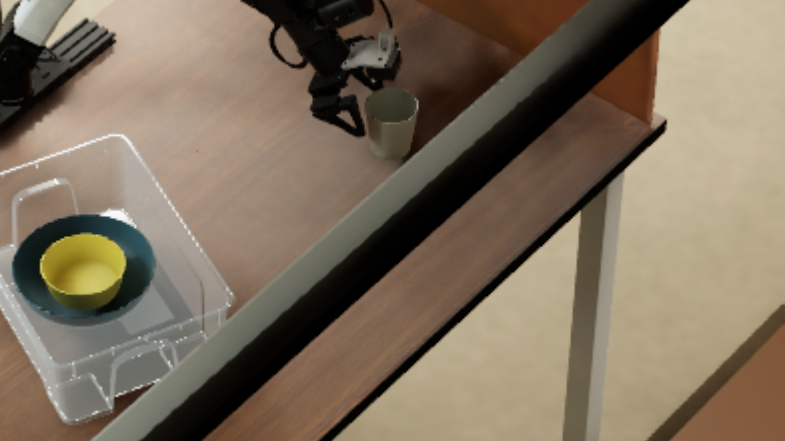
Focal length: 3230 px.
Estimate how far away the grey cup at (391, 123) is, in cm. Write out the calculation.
True size ≈ 10.3 cm
Edge pixels: (391, 88), (391, 160)
Apparent size = 160 - 88 = 72 px
Distance = focal length · true size / apparent size = 3230 · 10.3 / 72 = 462.1 cm
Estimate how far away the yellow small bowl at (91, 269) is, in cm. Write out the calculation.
True size ≈ 11.4 cm
Edge pixels: (42, 272), (123, 272)
Apparent size = 123 - 42 = 81 px
Distance = focal length · true size / apparent size = 3230 · 11.4 / 81 = 454.6 cm
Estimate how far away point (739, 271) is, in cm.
549.6
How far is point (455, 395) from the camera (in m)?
5.366
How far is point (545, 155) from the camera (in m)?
4.663
